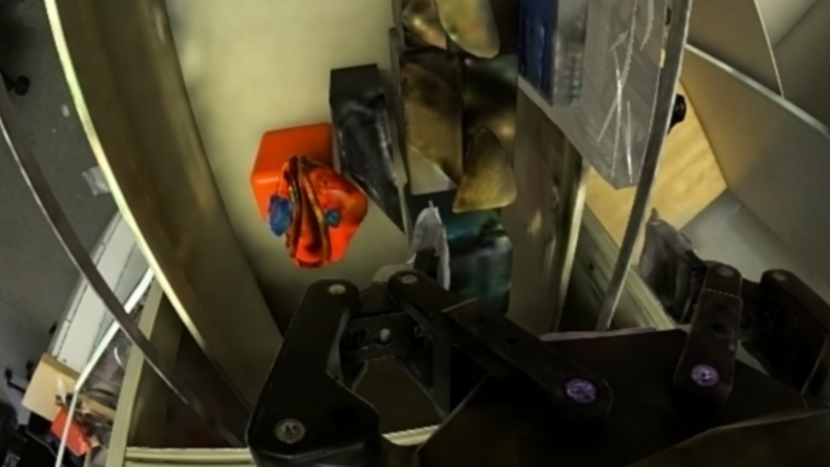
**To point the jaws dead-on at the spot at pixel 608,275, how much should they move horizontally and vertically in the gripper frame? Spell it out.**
Right: nine centimetres and down: ten centimetres

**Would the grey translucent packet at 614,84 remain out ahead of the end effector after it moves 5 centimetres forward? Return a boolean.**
True

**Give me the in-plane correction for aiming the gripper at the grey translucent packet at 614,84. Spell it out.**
Right: six centimetres and up: five centimetres

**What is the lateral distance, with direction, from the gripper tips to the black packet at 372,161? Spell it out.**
Left: ten centimetres

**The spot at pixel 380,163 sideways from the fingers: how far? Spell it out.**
Left: nine centimetres

